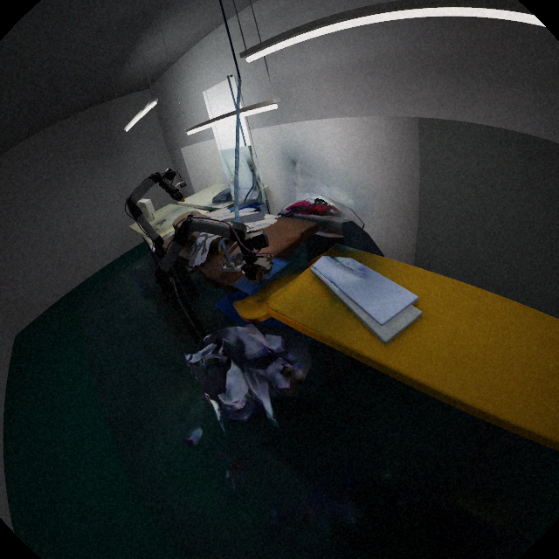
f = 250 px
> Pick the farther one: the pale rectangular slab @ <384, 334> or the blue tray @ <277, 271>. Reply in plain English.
Out of the pale rectangular slab @ <384, 334> and the blue tray @ <277, 271>, the one further from the camera is the blue tray.
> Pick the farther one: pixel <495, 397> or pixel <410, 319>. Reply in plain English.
Out of pixel <495, 397> and pixel <410, 319>, the one further from the camera is pixel <410, 319>.
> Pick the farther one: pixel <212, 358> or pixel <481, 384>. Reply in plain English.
Out of pixel <212, 358> and pixel <481, 384>, the one further from the camera is pixel <212, 358>.
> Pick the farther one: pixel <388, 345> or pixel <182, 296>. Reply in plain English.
Out of pixel <388, 345> and pixel <182, 296>, the one further from the camera is pixel <182, 296>.
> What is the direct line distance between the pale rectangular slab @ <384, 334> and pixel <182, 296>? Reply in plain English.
The estimated distance from pixel <182, 296> to the pale rectangular slab @ <384, 334> is 58.8 inches.
